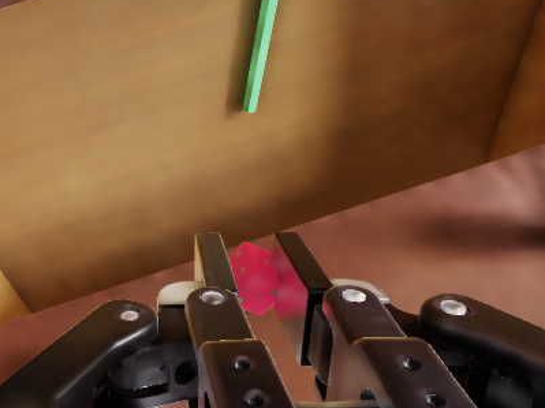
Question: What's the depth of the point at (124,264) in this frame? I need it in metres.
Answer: 0.375

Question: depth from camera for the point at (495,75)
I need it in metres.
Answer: 0.384

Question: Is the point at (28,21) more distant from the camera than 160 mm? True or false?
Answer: True.

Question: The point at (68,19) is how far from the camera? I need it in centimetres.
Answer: 24.0

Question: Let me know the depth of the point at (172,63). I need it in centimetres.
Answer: 28.0

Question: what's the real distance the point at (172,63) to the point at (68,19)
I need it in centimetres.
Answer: 5.7

